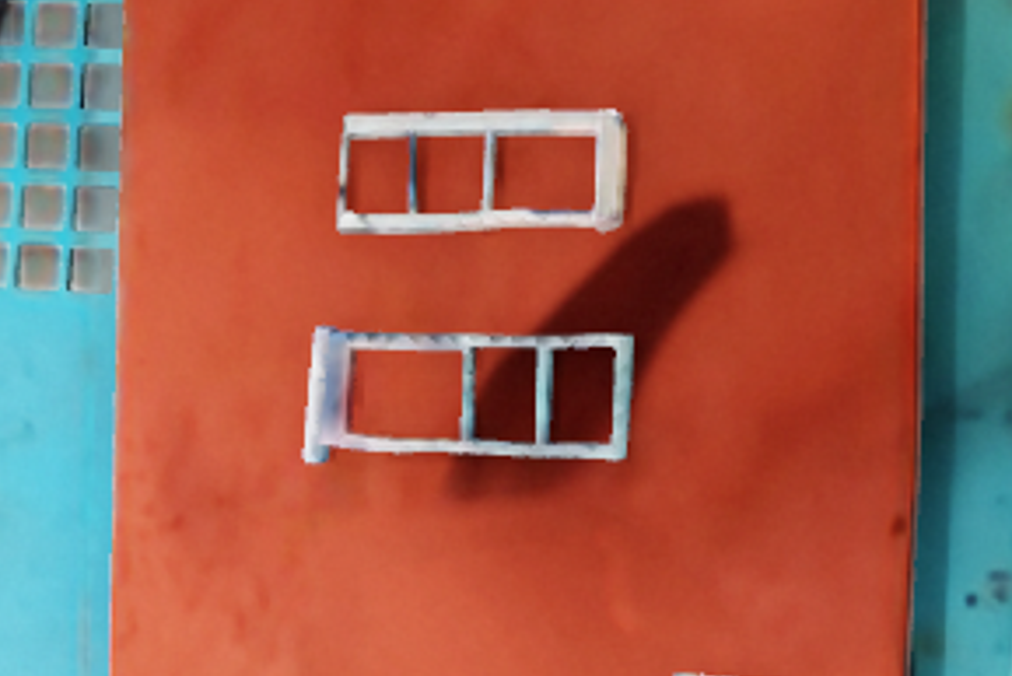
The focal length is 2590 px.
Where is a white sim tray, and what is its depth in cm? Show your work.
Position in the image: (513, 124)
Endpoints: (481, 112), (481, 230)
Span in the image = 230 - 112 = 118 px
True span ≈ 1.4 cm
Distance from the camera = focal length × true span / span in the image = 2590 × 1.4 / 118 = 30.7 cm
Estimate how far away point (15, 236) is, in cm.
34.4
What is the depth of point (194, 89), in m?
0.327
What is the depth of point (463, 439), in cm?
31.5
